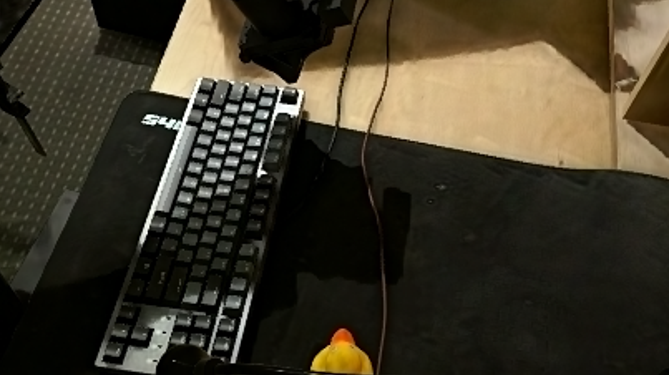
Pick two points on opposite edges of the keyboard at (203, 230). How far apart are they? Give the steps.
Real span ≈ 13.5 cm
Endpoints: (148, 217), (268, 247)
Span in pixels = sqrt((268 - 148)^2 + (247 - 217)^2) = 124 px
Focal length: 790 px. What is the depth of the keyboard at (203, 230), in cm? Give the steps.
Distance = focal length * real span / span in pixels = 790 * 13.5 / 124 = 86.0 cm
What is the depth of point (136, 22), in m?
1.919
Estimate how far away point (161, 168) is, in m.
0.898
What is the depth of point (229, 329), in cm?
75.9
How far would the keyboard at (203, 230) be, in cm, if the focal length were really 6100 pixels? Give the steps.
Distance = focal length * real span / span in pixels = 6100 * 13.5 / 124 = 664.1 cm
